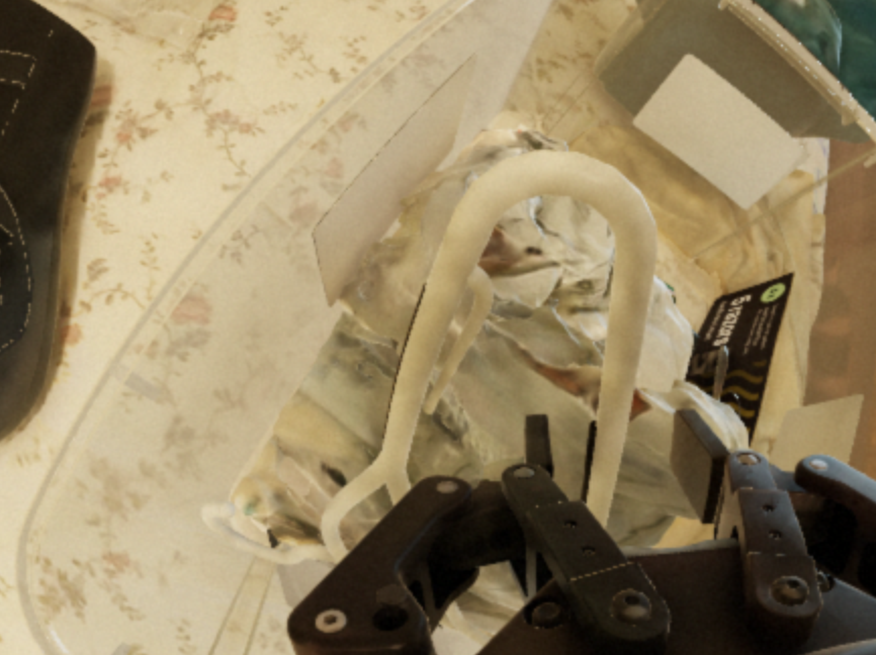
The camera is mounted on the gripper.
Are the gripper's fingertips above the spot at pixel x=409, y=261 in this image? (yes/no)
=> No.
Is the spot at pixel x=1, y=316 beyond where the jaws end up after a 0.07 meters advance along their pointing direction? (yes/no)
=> Yes
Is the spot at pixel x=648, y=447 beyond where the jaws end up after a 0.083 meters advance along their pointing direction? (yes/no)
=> No
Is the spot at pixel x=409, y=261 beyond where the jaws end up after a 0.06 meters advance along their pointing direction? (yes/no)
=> Yes
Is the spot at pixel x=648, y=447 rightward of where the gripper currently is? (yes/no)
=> Yes
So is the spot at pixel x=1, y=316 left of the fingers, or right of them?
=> That's left.
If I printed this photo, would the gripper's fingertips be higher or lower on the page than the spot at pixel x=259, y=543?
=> The gripper's fingertips are higher in the photo.
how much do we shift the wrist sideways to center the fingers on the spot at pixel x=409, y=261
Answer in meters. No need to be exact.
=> 0.09 meters to the left or so.
